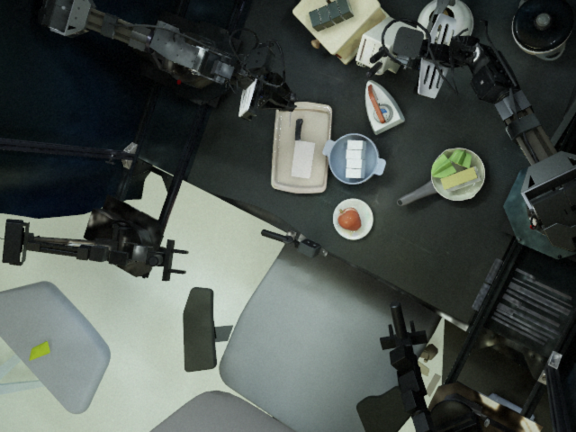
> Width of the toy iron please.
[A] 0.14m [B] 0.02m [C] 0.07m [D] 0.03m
C
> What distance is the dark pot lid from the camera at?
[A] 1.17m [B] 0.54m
A
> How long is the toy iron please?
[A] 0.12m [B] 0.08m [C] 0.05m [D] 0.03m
A
